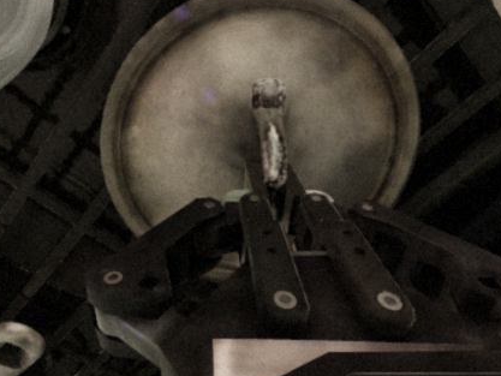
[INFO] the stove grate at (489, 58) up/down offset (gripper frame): Up: 2.2 inches.
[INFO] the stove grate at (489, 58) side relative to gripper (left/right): Right.
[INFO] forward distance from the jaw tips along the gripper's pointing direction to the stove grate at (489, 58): 2.5 inches.
